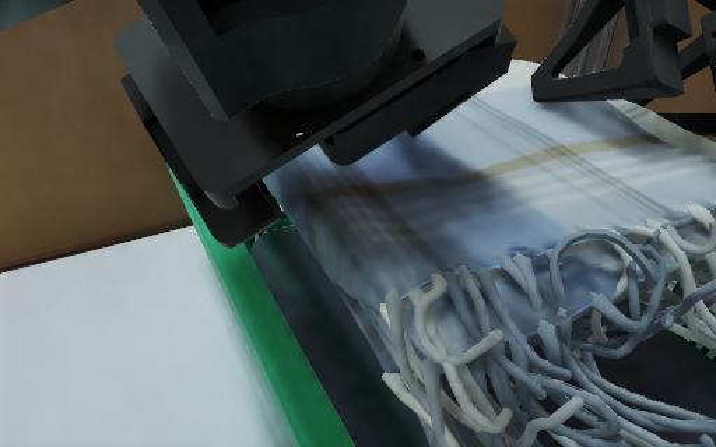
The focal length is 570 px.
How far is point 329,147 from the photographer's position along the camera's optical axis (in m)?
0.172

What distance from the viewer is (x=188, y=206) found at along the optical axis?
0.295 metres

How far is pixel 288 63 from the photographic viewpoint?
0.417 feet

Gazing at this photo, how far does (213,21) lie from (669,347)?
288mm

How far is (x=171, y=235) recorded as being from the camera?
44.6cm

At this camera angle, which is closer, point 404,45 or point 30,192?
point 404,45

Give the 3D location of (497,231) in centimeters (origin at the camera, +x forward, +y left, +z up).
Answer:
(19.6, -4.8, -0.3)

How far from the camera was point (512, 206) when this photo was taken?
0.694 ft

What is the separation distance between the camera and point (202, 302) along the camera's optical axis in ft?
1.262

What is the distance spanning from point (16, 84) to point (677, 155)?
0.367m

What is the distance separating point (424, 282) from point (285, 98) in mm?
69

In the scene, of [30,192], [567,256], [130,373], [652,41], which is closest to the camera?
[567,256]

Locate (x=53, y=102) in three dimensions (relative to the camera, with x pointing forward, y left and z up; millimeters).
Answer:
(366, 194, 77)

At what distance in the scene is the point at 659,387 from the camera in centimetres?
27.7

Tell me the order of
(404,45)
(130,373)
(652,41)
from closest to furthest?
(404,45), (652,41), (130,373)

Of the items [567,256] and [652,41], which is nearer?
[567,256]

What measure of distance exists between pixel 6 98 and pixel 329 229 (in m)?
0.263

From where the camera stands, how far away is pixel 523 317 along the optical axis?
17.2cm

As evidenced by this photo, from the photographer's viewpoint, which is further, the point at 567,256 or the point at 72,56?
the point at 72,56

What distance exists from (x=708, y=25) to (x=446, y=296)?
0.140m

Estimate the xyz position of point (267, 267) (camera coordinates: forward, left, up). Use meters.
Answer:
(0.354, 0.056, -0.027)

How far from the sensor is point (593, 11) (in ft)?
0.827
